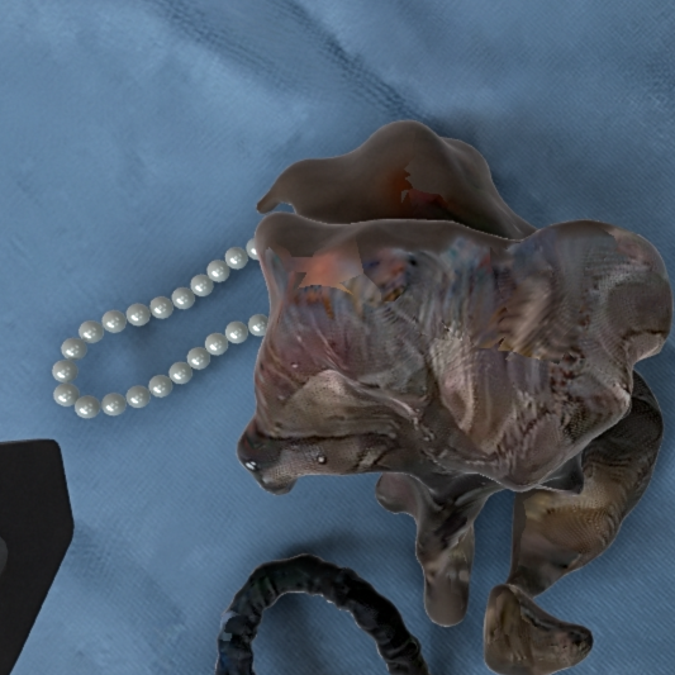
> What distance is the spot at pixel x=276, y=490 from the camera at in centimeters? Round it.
15 centimetres
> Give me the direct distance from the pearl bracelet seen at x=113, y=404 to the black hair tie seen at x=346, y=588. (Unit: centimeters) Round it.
7 centimetres
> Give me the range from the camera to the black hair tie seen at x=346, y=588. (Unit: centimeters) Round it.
17 centimetres
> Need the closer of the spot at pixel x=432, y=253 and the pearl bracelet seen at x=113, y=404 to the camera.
The spot at pixel x=432, y=253
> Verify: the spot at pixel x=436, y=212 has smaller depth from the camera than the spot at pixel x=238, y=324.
Yes
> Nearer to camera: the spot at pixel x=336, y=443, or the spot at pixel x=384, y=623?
The spot at pixel x=336, y=443
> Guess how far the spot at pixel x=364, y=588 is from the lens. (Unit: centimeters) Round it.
17 centimetres
